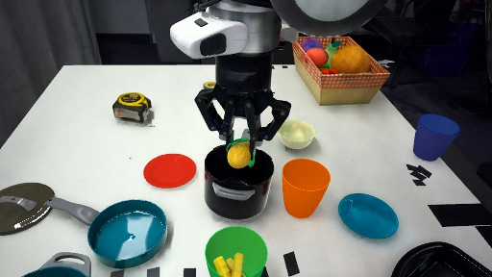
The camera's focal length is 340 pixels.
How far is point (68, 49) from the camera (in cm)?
198.2
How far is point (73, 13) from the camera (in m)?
2.034
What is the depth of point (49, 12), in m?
1.819
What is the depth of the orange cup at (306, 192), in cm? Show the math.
Physical span ~ 9.9 cm
Endpoints: (306, 158), (306, 218)
Span in the image = 218 - 158 = 60 px
Depth = focal length * physical span / span in the image = 340 * 9.9 / 60 = 56.1 cm
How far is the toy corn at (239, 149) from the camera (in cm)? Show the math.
Physical span ~ 4.4 cm
Endpoints: (238, 138), (243, 167)
Span in the image = sqrt((243 - 238)**2 + (167 - 138)**2) = 29 px
Depth = focal length * physical span / span in the image = 340 * 4.4 / 29 = 51.6 cm
